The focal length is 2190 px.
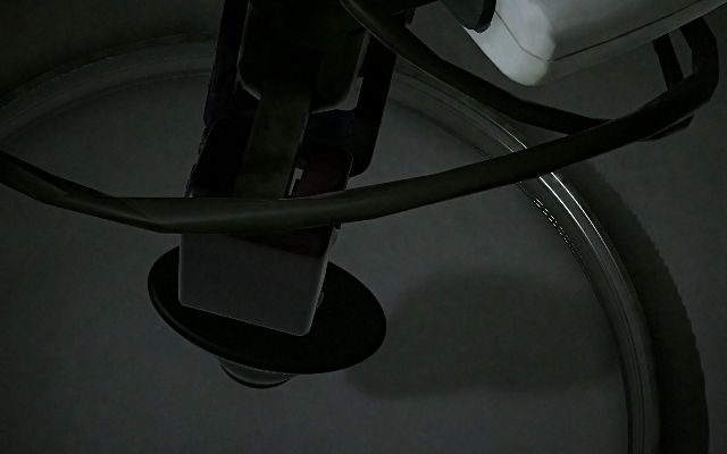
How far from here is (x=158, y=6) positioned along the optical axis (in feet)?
2.248

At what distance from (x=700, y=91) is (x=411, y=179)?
6.0 cm

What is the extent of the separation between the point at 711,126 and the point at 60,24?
0.675ft

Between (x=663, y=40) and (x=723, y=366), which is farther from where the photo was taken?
(x=723, y=366)

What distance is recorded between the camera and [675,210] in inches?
26.49

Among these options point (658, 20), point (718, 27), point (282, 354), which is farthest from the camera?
point (718, 27)

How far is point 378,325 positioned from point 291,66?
0.177 meters

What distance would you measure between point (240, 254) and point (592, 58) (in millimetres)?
110

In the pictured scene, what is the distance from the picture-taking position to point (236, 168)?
1.297 feet

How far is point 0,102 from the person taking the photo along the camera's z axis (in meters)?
0.645

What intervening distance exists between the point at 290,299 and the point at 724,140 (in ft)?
0.979

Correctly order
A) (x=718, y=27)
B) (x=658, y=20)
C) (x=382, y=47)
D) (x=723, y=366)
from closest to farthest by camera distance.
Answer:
1. (x=658, y=20)
2. (x=382, y=47)
3. (x=723, y=366)
4. (x=718, y=27)

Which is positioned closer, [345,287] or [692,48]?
[692,48]

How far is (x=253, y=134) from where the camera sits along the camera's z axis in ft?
1.305

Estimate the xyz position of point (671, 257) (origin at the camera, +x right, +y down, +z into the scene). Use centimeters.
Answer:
(9.4, 0.9, 66.5)

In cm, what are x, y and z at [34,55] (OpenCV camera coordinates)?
(-10.1, -5.3, 67.1)

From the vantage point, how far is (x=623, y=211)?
0.670 meters

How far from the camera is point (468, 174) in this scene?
34.0cm

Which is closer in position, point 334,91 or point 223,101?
point 334,91

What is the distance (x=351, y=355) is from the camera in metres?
0.566

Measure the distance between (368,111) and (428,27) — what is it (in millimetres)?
266

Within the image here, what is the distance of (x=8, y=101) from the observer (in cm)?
64.6

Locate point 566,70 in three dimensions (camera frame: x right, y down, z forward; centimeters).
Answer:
(2.9, -2.2, 31.2)
